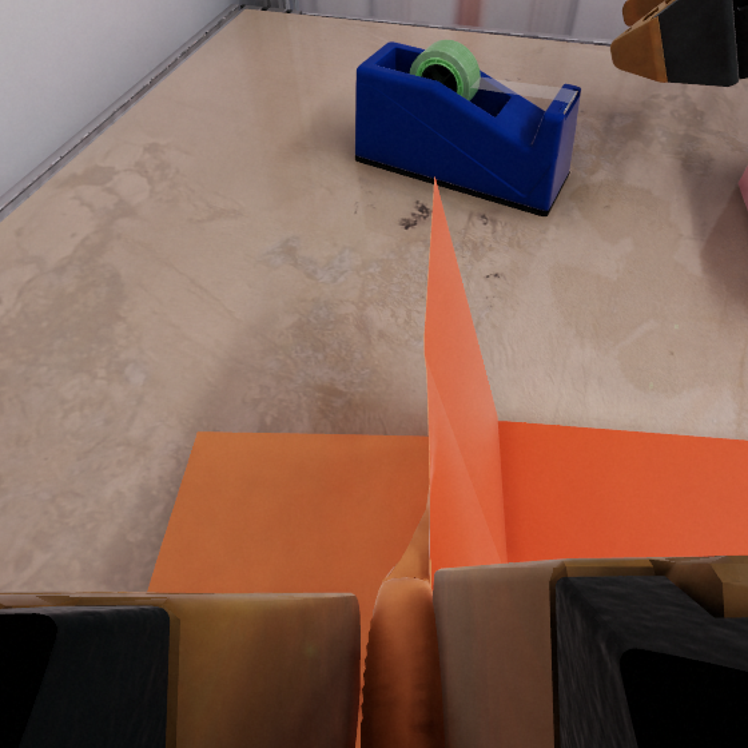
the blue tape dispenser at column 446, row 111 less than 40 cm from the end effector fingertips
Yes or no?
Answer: yes
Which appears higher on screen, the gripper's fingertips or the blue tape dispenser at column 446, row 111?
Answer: the blue tape dispenser at column 446, row 111
